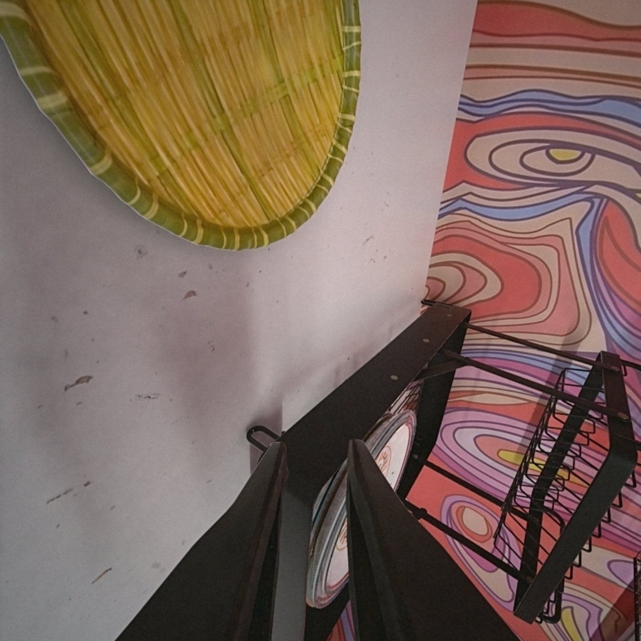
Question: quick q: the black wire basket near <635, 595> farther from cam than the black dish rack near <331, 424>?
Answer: yes

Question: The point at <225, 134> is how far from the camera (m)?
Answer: About 0.163 meters.

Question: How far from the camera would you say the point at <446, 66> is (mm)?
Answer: Close to 359 millimeters.

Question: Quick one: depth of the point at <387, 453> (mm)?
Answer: Estimated at 376 millimeters.

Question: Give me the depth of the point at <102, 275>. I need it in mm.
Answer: Around 144 millimeters.

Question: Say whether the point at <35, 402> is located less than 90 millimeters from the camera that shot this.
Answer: no

